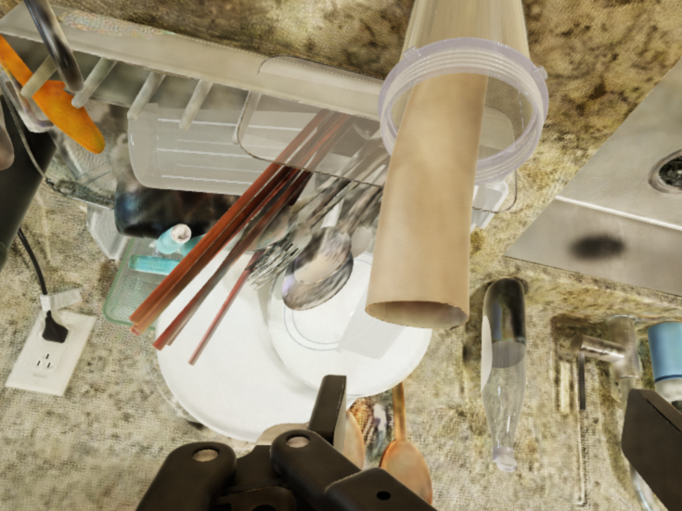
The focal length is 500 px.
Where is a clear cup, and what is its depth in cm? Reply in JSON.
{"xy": [452, 22], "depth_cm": 29.2}
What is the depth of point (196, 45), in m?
0.393
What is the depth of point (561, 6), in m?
0.386
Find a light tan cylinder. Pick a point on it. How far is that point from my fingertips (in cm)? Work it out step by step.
Where the fingertips would meet: pixel (477, 392), depth ≈ 16.7 cm
Light tan cylinder: pixel (425, 196), depth ≈ 27.4 cm
Forward = object depth - fingertip depth = 27.4 - 16.7 = 10.7 cm
Right of the fingertips ≈ -0.7 cm
Down from the fingertips ≈ -8.6 cm
Total distance = sqrt(forward^2 + right^2 + down^2) = sqrt(10.7^2 + (-0.7)^2 + (-8.6)^2) = 13.7 cm
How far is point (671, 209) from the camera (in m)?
0.810
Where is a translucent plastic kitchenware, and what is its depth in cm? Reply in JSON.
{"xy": [263, 134], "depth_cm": 36.4}
